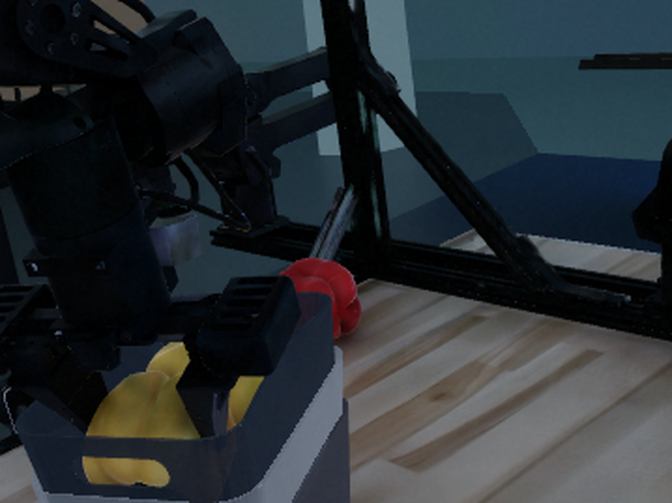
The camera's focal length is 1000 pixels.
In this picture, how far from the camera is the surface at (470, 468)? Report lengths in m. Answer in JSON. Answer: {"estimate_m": 0.723}
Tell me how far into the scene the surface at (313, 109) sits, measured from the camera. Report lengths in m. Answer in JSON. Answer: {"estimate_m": 1.328}
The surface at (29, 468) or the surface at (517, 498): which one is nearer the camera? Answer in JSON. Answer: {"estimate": "surface at (517, 498)"}
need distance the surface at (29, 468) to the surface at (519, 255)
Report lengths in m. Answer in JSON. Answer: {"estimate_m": 0.490}
